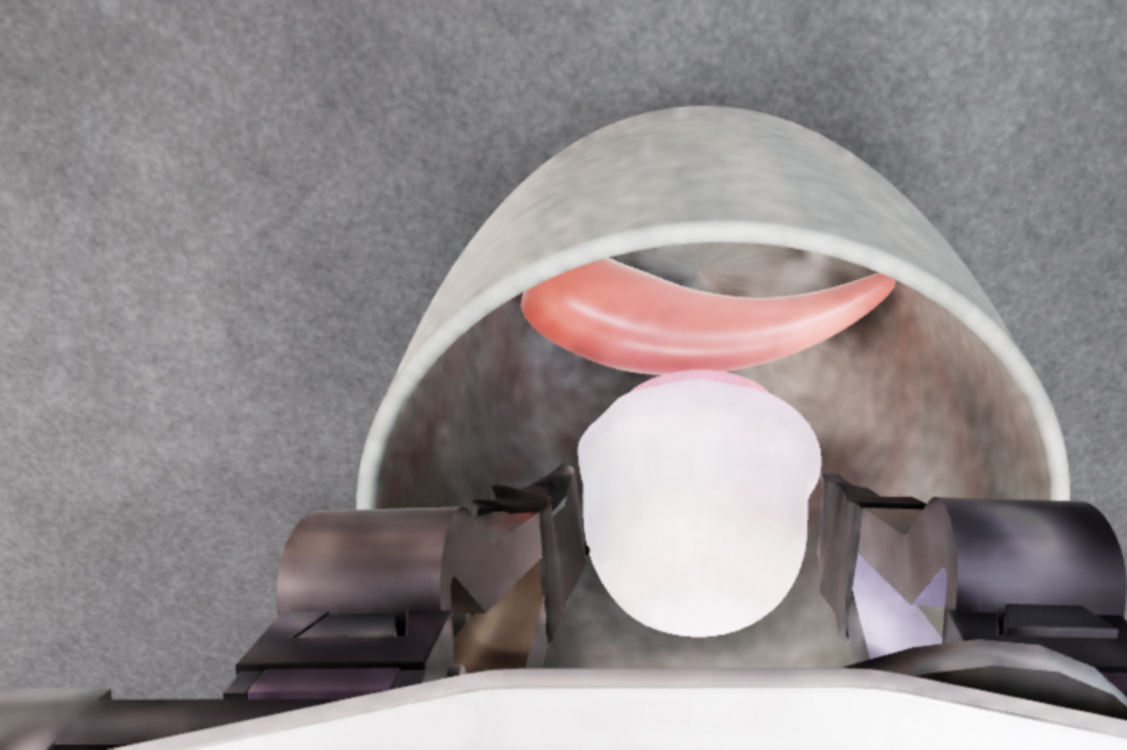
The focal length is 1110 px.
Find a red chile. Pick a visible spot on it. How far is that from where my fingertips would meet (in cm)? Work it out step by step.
Where the fingertips would meet: pixel (696, 505), depth ~ 20.5 cm
Red chile: pixel (631, 336), depth ~ 21.8 cm
Forward = object depth - fingertip depth = 21.8 - 20.5 = 1.3 cm
Right of the fingertips ~ -1.3 cm
Down from the fingertips ~ -3.1 cm
Total distance = sqrt(forward**2 + right**2 + down**2) = sqrt(1.3**2 + (-1.3)**2 + (-3.1)**2) = 3.6 cm
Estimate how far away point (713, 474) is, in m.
0.192
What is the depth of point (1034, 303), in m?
0.257
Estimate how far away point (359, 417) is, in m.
0.270
